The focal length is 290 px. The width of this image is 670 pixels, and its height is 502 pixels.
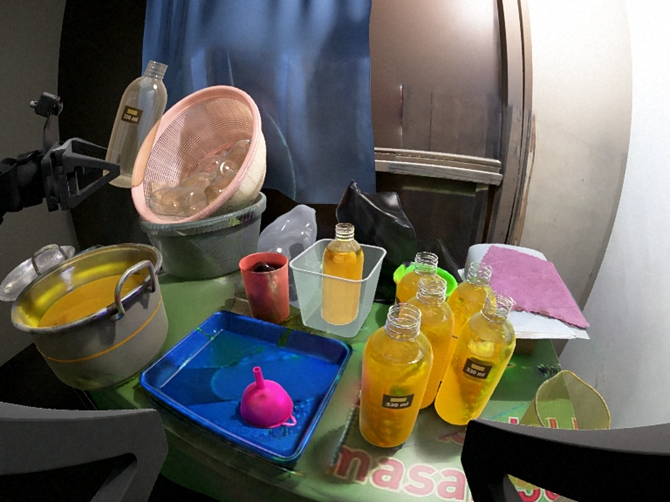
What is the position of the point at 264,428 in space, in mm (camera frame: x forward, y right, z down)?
(279, -79, 201)

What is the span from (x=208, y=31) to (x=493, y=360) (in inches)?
36.23

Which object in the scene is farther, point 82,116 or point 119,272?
point 82,116

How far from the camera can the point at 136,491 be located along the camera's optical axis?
0.130 ft

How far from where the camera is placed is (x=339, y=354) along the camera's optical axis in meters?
0.385

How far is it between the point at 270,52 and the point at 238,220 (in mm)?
433

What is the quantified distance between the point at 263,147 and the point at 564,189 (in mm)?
728

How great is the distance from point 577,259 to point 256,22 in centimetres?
104.6

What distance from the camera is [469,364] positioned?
0.245m

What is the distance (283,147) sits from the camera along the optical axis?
27.20 inches

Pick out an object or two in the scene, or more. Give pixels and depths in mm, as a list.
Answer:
- juice bottle (384, 355): 220 mm
- blue plastic tray (201, 380): 339 mm
- clear square plastic container (324, 306): 417 mm

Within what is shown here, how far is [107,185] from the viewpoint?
1.123m

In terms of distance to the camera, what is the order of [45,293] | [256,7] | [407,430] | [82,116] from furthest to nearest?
1. [82,116]
2. [256,7]
3. [45,293]
4. [407,430]

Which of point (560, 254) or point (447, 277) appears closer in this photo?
point (447, 277)

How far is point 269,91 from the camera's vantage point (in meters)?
0.628

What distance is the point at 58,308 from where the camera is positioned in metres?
0.333

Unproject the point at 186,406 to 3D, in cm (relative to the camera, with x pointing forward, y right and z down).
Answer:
(29.5, -18.7, 19.5)

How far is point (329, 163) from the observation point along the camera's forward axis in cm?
65.8
